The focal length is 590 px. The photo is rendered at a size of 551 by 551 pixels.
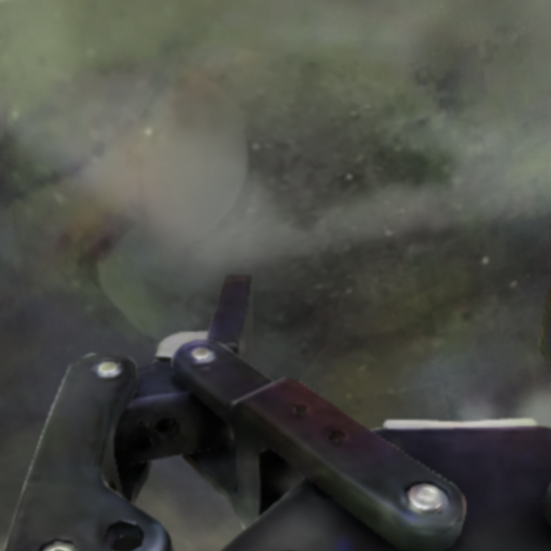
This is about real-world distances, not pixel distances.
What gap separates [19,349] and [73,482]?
0.249 meters

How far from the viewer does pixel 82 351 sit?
302mm

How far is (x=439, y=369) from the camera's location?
0.961ft

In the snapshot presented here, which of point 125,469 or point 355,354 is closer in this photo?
point 125,469

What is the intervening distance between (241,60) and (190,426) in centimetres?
18.1

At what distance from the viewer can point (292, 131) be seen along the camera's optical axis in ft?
0.840

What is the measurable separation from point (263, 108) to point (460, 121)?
0.290 ft

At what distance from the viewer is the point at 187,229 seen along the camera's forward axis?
0.275m

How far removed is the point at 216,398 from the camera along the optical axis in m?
0.103

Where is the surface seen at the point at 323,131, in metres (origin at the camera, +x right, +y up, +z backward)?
(0.021, 0.064, -0.255)

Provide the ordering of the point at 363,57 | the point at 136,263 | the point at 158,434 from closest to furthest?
the point at 158,434, the point at 363,57, the point at 136,263

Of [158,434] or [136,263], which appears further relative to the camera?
[136,263]

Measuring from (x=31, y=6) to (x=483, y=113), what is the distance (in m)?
0.214

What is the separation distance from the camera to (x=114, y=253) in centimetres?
28.1

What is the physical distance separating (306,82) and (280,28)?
0.087 ft

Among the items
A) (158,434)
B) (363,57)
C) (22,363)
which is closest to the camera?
(158,434)

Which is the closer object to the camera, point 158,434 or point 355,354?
point 158,434

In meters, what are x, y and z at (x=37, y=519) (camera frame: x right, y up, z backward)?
(-0.034, -0.034, -0.074)

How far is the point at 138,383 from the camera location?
11.3 centimetres

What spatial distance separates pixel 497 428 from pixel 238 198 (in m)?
0.190

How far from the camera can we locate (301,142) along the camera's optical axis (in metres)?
0.258

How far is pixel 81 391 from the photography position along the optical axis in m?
0.103

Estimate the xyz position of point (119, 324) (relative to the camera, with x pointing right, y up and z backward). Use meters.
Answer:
(-0.080, -0.025, -0.295)
